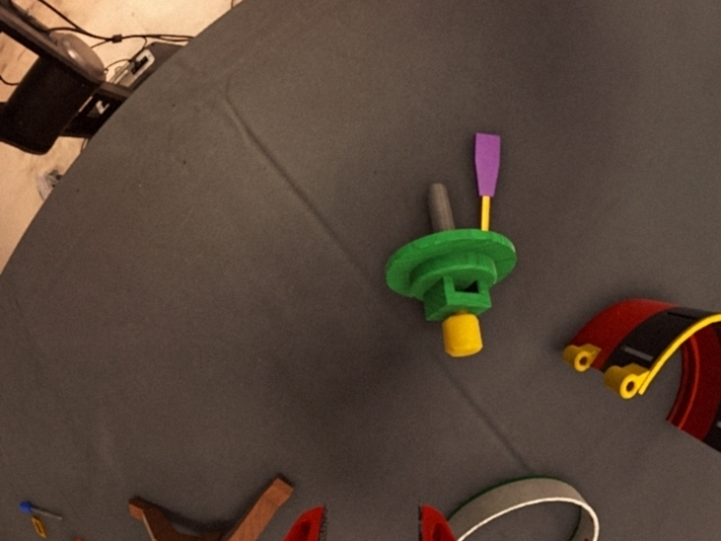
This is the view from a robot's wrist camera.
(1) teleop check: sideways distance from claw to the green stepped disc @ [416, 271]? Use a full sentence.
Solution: The off-center distance of the green stepped disc @ [416, 271] from the gripper centerline is 2.1 centimeters right.
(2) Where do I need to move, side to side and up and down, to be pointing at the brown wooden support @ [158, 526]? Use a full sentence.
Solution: The planar move that aligns the end effector with the brown wooden support @ [158, 526] is 17.3 centimeters left and 12.3 centimeters down.
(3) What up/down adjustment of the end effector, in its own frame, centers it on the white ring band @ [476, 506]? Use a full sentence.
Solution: The gripper's vertical error to the white ring band @ [476, 506], expressed in its own frame, is 8.2 centimeters down.
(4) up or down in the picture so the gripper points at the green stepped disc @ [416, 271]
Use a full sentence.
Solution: In my own camera frame, to point at the green stepped disc @ [416, 271] I have to go up.
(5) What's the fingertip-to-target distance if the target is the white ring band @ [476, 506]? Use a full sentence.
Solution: The white ring band lies roughly 15.2 centimeters from the fingertips.
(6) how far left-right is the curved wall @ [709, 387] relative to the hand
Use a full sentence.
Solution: Centering the tool tip on the curved wall @ [709, 387] calls for a sideways translation of 25.9 centimeters right.
